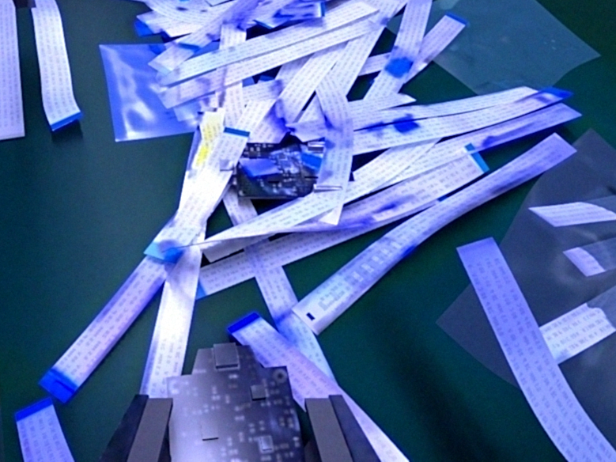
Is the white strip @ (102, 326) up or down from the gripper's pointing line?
up
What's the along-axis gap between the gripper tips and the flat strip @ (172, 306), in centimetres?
7.3 cm
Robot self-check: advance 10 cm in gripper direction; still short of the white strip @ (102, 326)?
no
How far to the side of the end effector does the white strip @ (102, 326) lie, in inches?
2.3 in to the left
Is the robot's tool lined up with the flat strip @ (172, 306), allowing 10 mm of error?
no
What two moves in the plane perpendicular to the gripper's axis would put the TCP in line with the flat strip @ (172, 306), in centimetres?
2.8 cm to the left; 1.7 cm up
